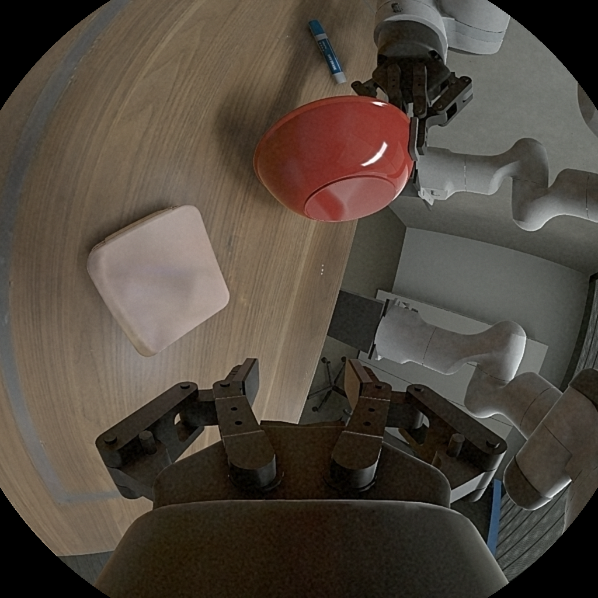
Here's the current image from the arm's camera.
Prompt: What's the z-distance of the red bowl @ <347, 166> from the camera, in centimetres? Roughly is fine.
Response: Approximately 16cm

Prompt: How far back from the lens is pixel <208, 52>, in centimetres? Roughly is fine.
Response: Approximately 15cm

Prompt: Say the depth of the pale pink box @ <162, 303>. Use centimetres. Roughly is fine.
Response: Approximately 17cm

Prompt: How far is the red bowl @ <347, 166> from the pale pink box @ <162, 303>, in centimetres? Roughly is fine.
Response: Approximately 17cm

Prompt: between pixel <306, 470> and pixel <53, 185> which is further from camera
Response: Pixel <53, 185>

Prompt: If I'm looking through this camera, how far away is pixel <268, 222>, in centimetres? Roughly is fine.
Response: Approximately 28cm

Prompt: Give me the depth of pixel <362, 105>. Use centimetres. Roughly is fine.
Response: Approximately 13cm

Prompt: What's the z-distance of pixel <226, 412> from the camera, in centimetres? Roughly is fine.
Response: Approximately 7cm

